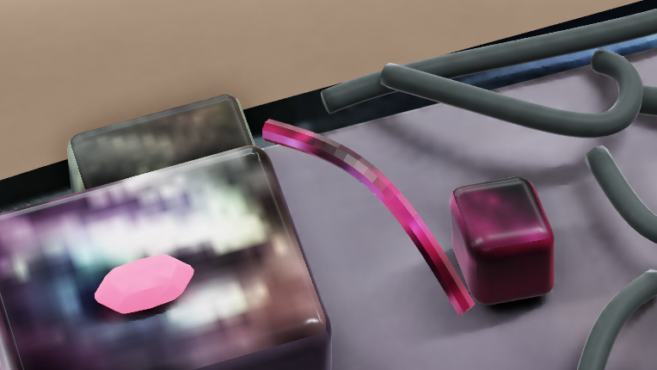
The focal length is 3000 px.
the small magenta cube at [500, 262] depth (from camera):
19.4 inches
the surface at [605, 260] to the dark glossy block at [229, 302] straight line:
2.9 inches
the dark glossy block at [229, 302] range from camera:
18.7 inches
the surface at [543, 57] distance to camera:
20.8 inches
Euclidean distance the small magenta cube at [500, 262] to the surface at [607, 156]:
1.3 inches
